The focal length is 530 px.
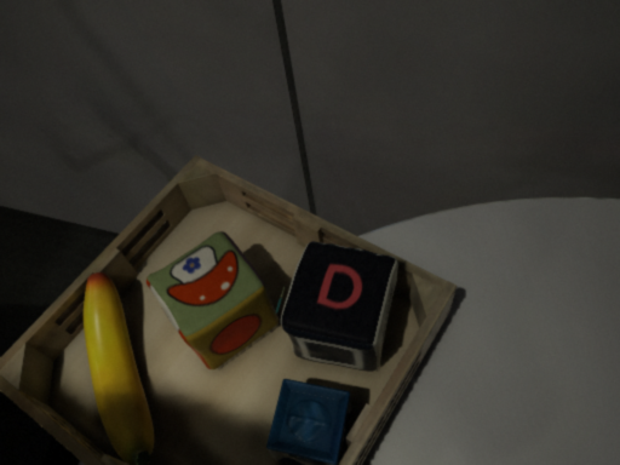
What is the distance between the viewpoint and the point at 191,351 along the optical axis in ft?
1.642

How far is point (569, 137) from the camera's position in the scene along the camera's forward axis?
2.390 ft

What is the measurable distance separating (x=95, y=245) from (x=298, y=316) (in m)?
1.246

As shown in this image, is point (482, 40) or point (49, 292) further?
point (49, 292)

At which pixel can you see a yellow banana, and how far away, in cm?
[113, 405], 44.4 cm

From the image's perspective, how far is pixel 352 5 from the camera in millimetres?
663

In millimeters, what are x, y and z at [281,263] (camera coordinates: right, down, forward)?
(-29, 31, 542)

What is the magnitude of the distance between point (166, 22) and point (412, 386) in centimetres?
62.2

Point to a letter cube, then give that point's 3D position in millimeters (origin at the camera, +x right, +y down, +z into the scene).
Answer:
[352, 321], at (33, 69, 415)

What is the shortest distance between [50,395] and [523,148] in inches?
26.42

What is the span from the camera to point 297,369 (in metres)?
0.481

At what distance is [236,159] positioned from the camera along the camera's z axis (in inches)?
40.20

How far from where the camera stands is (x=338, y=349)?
43.0 centimetres

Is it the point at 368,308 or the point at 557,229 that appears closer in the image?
the point at 368,308

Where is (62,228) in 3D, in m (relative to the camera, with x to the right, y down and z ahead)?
(-0.723, -0.012, 1.562)

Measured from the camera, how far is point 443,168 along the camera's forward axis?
2.824ft

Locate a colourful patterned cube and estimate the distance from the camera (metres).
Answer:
(217,311), 0.433 metres

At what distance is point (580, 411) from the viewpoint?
1.453 feet

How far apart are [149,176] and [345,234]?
2.617ft

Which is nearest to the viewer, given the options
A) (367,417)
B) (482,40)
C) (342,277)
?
(367,417)
